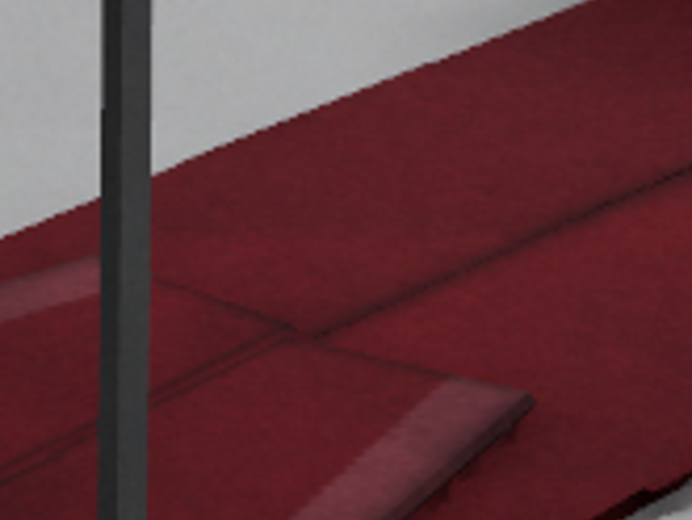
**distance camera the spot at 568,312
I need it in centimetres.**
Roughly 113.5 cm.

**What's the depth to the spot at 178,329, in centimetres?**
Roughly 111.4 cm.

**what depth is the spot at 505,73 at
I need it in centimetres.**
Roughly 126.4 cm.

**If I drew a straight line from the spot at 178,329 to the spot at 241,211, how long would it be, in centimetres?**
Roughly 7.3 cm.

